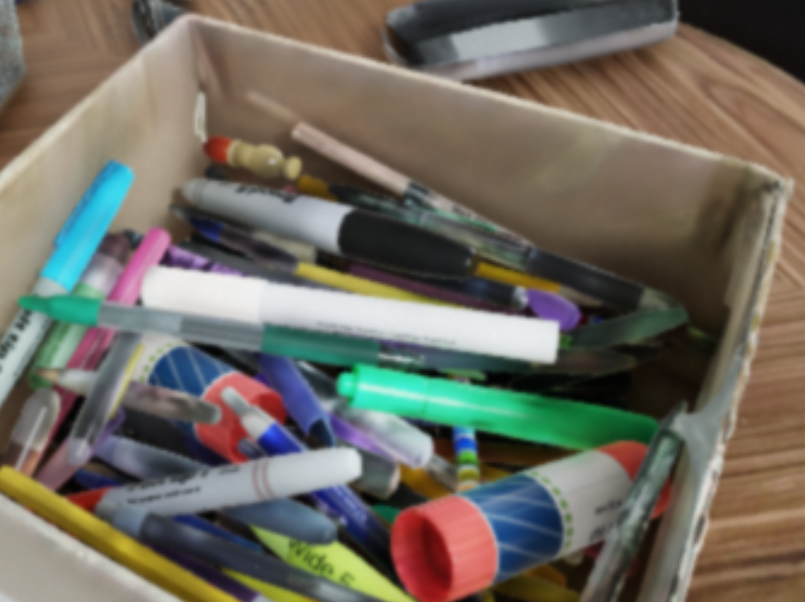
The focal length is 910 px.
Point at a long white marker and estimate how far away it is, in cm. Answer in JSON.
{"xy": [432, 331], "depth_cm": 30.7}
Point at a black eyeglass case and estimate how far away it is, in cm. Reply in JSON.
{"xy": [449, 42], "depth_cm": 47.8}
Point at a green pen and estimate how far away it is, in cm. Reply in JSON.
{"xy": [288, 345], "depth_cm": 31.0}
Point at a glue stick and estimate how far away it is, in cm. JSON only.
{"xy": [442, 530], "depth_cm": 24.0}
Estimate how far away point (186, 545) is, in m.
0.26
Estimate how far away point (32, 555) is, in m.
0.24
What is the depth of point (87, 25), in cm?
56.6
